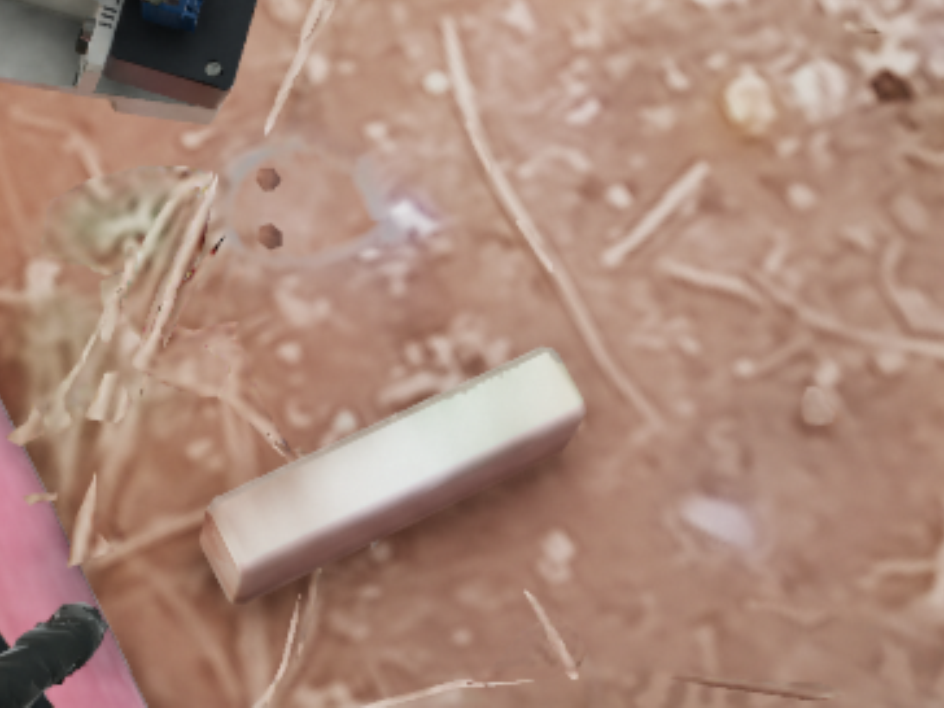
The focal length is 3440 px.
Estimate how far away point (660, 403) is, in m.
0.99
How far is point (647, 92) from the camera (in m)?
1.04
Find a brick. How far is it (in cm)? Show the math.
Location: (354, 501)
Endpoints: (208, 561), (575, 385)
Apparent size = √((575 − 208)² + (561 − 385)²) = 407 px
Actual size ≈ 11.3 cm
Depth = focal length × actual size / apparent size = 3440 × 11.3 / 407 = 95.5 cm
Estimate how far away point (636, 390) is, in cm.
99.6
